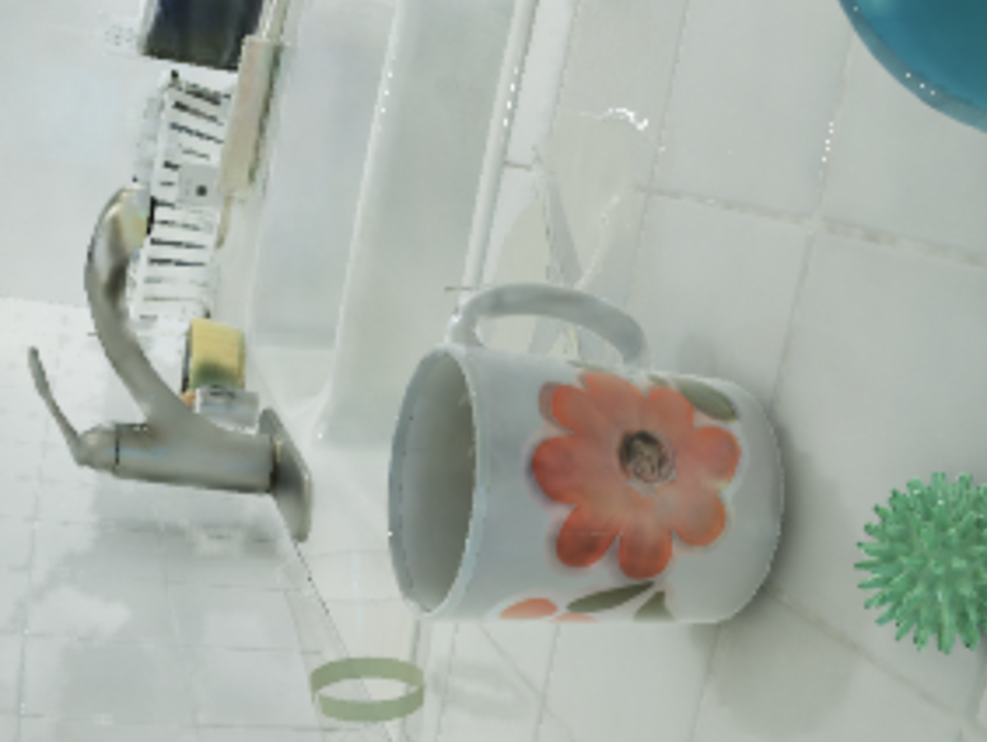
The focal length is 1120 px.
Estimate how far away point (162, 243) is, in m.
1.576
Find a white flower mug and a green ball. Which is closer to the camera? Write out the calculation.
White flower mug: at (656, 477), depth ≈ 31.4 cm
Green ball: at (929, 586), depth ≈ 23.4 cm
Comparison: 23.4 < 31.4
Closer: green ball
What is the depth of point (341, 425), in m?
0.940
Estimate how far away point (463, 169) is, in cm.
96.4
